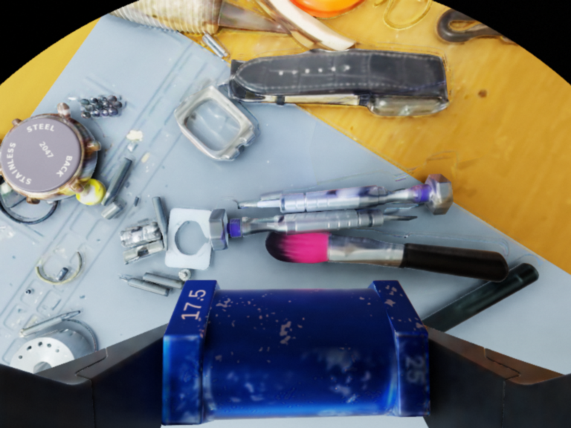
[request] What is the distance between the camera and pixel (21, 197)? (in mm) Just the number.
[reply] 158
[request] depth of the black leather watch strap @ (339, 82)
(in mm) Just the number.
[reply] 154
[request] How far does the camera sit from the pink tipped brush @ (442, 258)? (in mm) Just the number.
[reply] 148
[request] What depth would a depth sensor at the camera report for pixel (25, 268)? (in mm) Just the number.
[reply] 158
[request] Out of pixel (348, 412) and pixel (255, 44), which one is the farther away?
[reply] pixel (255, 44)
[request] From where this photo was taken, how far away is the round watch @ (48, 158)? (in mm) Just the number.
[reply] 147
